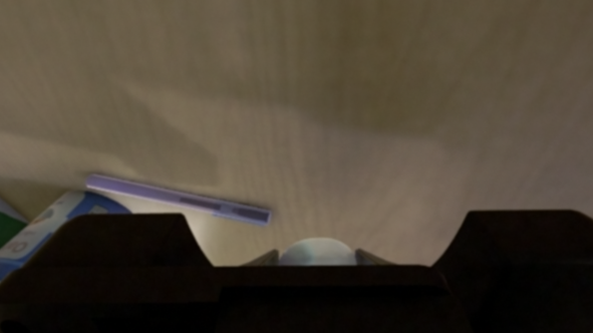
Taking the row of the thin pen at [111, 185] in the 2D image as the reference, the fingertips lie below it.
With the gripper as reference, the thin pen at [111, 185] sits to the left.
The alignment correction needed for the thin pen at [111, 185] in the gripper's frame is 15.0 centimetres to the left and 1.2 centimetres down.
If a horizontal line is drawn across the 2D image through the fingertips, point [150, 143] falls above it.
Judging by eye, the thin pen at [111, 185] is 22.5 centimetres from the camera.
